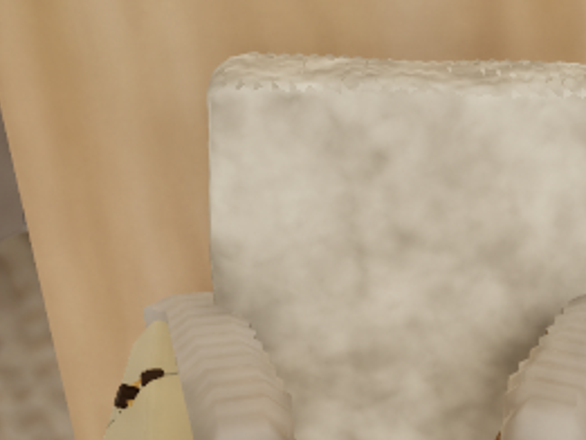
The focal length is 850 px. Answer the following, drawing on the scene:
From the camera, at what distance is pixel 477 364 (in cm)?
14.3

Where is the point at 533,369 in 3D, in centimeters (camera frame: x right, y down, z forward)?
(2.8, 1.7, 9.5)

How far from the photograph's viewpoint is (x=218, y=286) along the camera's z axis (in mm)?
144

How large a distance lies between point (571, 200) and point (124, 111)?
11.4 cm

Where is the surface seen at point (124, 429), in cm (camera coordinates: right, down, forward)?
(-2.1, 2.7, 11.2)

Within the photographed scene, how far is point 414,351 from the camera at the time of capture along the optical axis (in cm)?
14.4

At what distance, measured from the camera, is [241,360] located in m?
0.113

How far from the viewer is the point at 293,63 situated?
0.471ft

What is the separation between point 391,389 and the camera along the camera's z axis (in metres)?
0.147

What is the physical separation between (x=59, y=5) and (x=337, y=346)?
0.108 m

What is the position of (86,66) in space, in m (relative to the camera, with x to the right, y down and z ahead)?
(-0.046, -0.035, 0.205)

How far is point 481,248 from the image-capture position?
13.6 centimetres

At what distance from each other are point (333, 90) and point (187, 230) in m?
0.090

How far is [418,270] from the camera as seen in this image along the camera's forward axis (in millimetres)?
139

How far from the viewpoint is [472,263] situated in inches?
5.40
